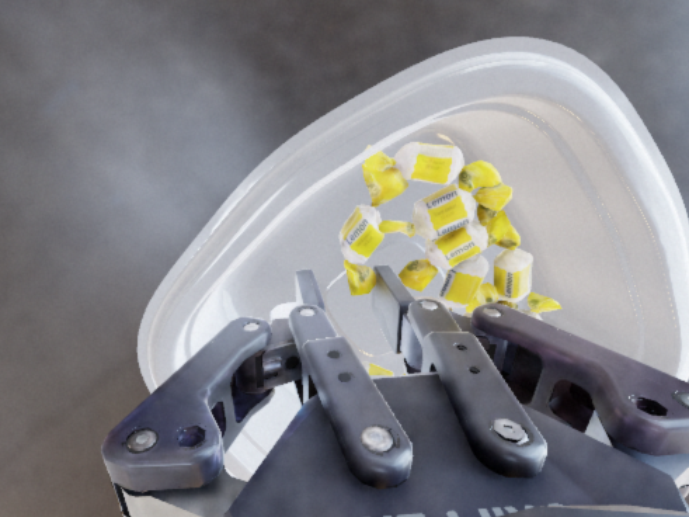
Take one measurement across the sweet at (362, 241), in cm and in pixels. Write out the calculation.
True span ≈ 4.6 cm
Edge pixels: (349, 284), (386, 170)
Span in the image = sqrt((386 - 349)^2 + (284 - 170)^2) = 120 px
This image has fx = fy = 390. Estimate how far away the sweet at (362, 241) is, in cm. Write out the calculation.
Distance from the camera = focal length * true span / span in the image = 390 * 4.6 / 120 = 14.9 cm
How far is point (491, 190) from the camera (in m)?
0.15
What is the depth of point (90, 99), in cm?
14.2
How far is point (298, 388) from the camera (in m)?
0.12
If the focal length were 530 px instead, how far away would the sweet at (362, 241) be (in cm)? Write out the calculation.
Distance from the camera = focal length * true span / span in the image = 530 * 4.6 / 120 = 20.3 cm
